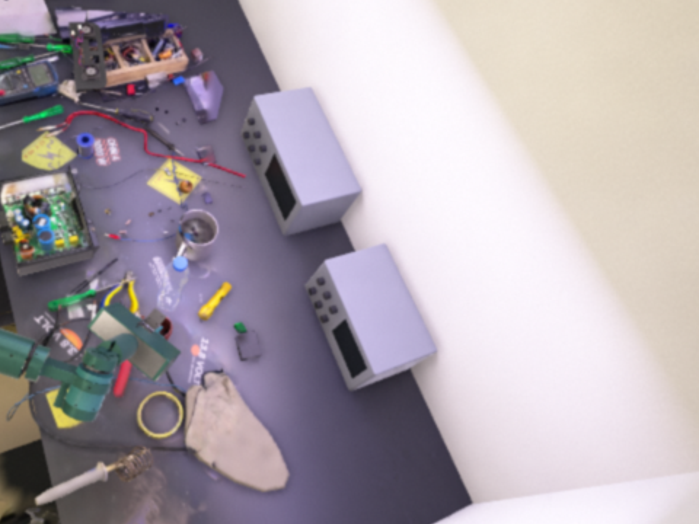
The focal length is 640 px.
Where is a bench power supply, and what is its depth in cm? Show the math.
Location: (373, 293)
Edges: (344, 254), (394, 373)
Span in the image = √((394 − 344)² + (373 − 254)²) = 129 px
Real span ≈ 26.8 cm
Depth = focal length × real span ÷ span in the image = 640 × 26.8 ÷ 129 = 133.0 cm
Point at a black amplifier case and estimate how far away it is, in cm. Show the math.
Location: (38, 223)
Edges: (32, 173), (57, 266)
Span in the image = √((57 − 32)² + (266 − 173)²) = 96 px
Real span ≈ 21.4 cm
Depth = focal length × real span ÷ span in the image = 640 × 21.4 ÷ 96 = 142.7 cm
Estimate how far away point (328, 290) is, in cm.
138.1
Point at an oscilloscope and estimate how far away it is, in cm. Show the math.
Location: (286, 122)
Edges: (272, 93), (327, 223)
Span in the image = √((327 − 272)² + (223 − 93)²) = 141 px
Real span ≈ 34.4 cm
Depth = focal length × real span ÷ span in the image = 640 × 34.4 ÷ 141 = 156.1 cm
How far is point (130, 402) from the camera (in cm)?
126.9
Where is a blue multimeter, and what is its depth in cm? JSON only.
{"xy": [38, 77], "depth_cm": 153.4}
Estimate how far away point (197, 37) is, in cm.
178.4
